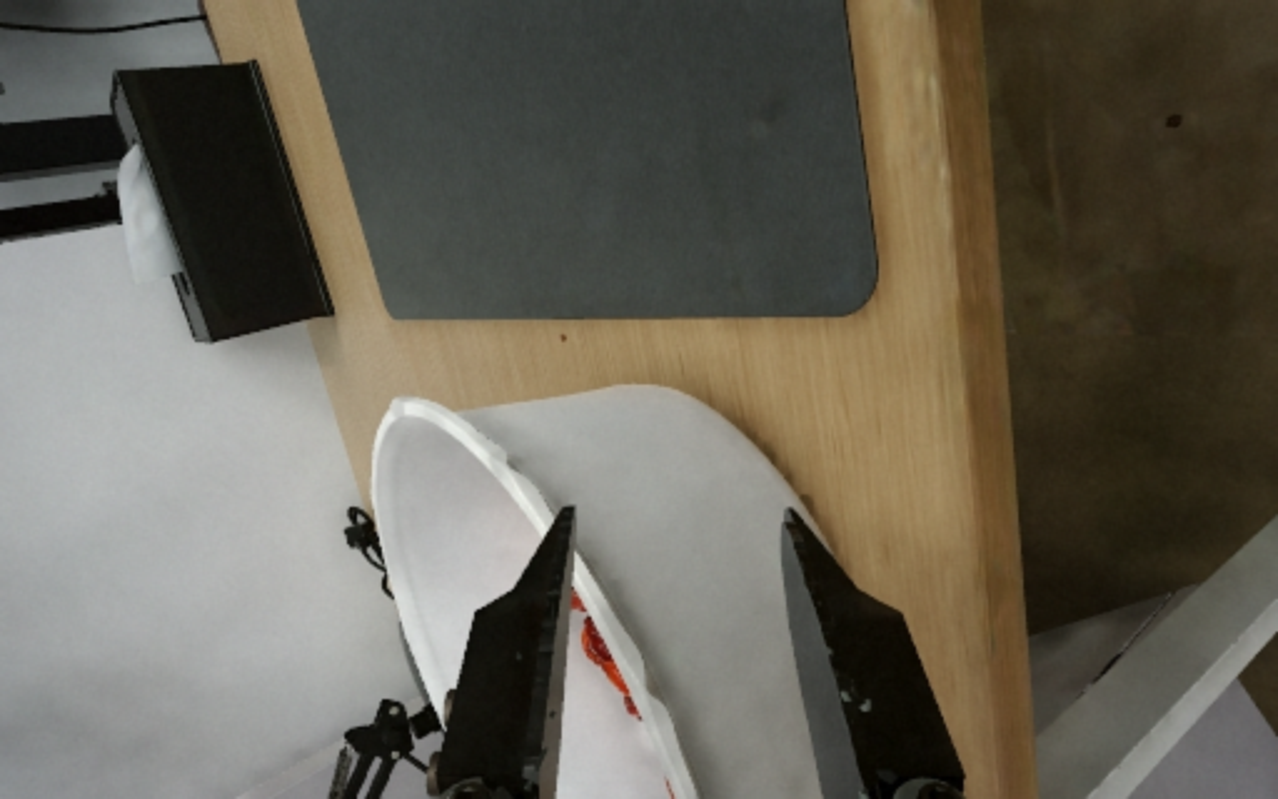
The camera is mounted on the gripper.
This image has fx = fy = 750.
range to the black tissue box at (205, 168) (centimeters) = 56.8
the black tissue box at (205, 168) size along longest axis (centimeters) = 19.8
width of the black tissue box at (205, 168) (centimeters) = 13.6
